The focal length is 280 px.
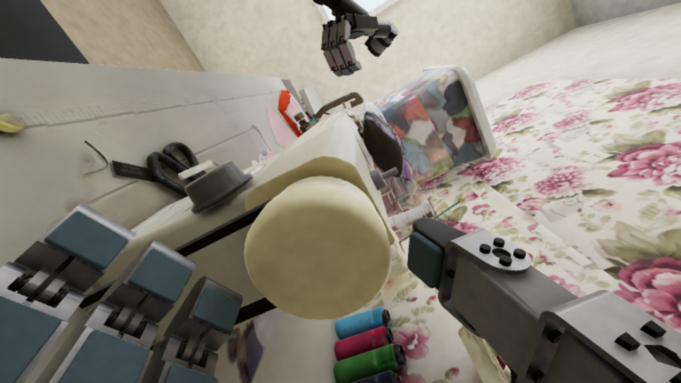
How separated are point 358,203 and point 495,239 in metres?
0.060

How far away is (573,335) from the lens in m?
0.074

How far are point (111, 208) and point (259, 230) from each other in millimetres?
203

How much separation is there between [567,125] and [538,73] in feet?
2.783

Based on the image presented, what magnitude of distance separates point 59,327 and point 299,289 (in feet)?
0.299

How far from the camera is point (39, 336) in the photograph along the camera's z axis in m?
0.087

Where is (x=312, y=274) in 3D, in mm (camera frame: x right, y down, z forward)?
(-15, 43, 144)

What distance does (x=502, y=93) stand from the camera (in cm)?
154.8

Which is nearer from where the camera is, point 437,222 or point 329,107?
point 437,222

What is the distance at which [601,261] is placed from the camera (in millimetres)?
470

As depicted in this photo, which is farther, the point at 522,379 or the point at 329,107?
the point at 329,107

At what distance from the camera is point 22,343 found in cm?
8.3

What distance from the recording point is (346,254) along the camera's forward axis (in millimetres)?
139

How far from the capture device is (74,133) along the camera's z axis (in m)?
0.250

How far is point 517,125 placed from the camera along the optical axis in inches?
43.09

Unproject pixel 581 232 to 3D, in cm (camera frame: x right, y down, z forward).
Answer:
(46.8, 8.0, 53.8)

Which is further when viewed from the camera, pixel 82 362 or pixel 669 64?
pixel 669 64
